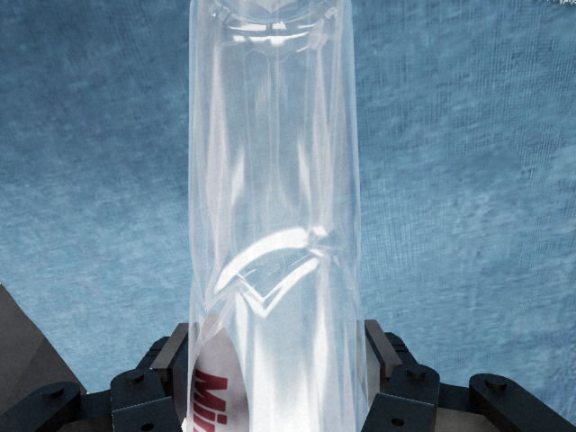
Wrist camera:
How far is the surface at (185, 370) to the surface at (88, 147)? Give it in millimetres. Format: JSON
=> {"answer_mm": 190}
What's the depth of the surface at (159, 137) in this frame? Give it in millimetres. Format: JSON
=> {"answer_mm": 260}
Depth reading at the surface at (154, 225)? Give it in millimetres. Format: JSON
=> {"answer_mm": 299}
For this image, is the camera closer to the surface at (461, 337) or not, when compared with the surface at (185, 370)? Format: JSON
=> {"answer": false}
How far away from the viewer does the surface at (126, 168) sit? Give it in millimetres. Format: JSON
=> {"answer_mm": 272}
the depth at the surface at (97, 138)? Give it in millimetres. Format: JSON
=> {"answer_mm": 260}
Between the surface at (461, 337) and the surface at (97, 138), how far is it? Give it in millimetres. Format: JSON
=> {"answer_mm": 344}
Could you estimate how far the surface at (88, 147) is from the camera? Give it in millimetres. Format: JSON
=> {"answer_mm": 263}
